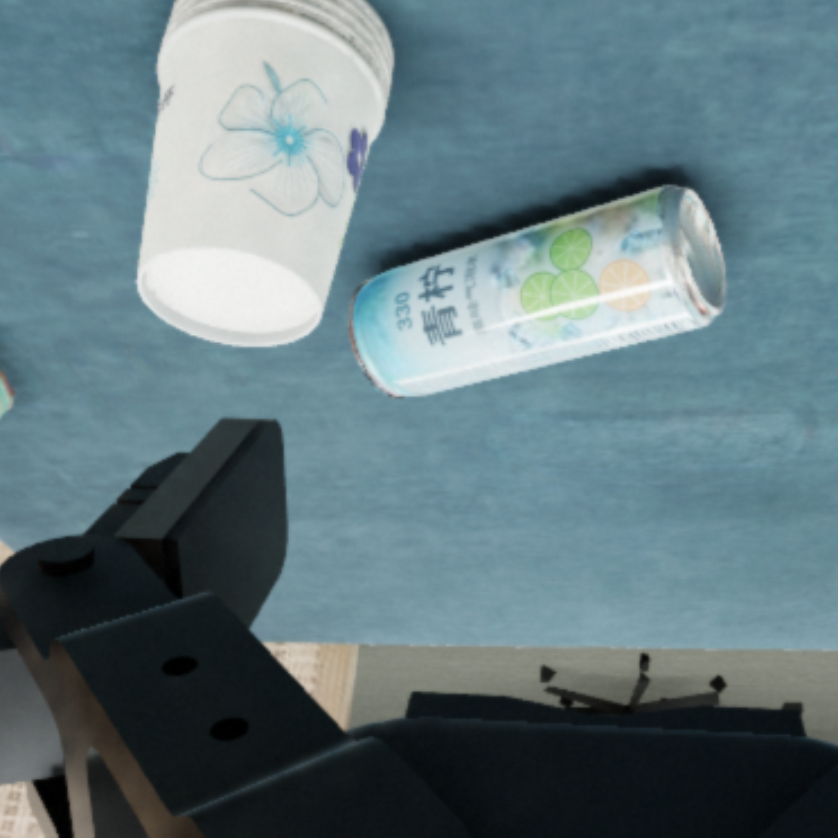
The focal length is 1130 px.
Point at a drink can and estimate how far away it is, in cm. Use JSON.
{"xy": [591, 280], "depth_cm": 41.5}
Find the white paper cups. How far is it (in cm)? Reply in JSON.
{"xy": [325, 21], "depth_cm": 34.4}
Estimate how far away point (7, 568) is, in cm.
10.4
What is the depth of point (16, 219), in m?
0.467
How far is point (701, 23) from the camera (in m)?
0.365
